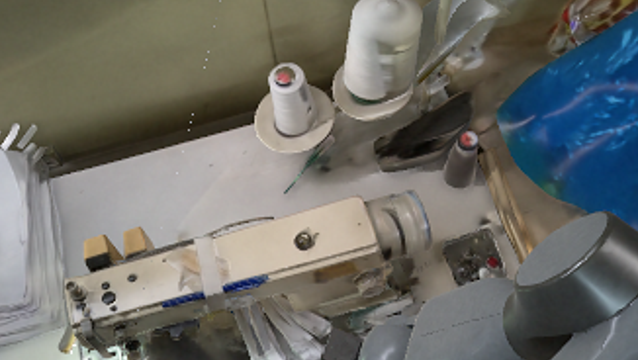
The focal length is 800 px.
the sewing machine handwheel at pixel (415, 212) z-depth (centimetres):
112
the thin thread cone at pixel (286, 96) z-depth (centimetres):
120
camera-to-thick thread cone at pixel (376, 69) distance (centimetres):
120
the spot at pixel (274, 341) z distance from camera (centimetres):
121
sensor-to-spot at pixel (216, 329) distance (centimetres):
127
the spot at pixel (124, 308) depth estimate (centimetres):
107
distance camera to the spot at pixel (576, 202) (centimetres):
128
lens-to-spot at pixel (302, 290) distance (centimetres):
114
